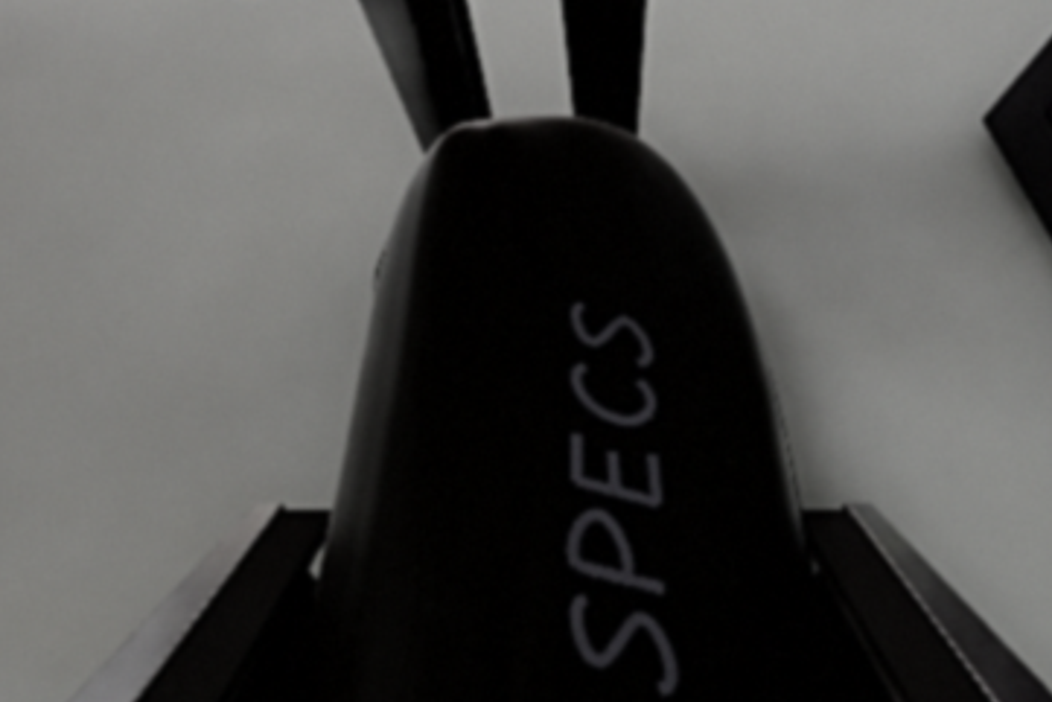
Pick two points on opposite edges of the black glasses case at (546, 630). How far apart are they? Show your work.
Physical size ≈ 6.3 cm
Opposite edges: (306, 630), (821, 630)
Apparent size = 821 − 306 = 515 px
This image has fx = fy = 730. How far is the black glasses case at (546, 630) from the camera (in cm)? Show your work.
Distance from the camera = focal length × physical size / apparent size = 730 × 6.3 / 515 = 8.9 cm
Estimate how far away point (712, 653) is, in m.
0.083
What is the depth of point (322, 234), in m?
0.196
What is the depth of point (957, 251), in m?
0.173
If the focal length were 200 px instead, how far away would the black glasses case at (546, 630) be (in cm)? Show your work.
Distance from the camera = focal length × physical size / apparent size = 200 × 6.3 / 515 = 2.4 cm
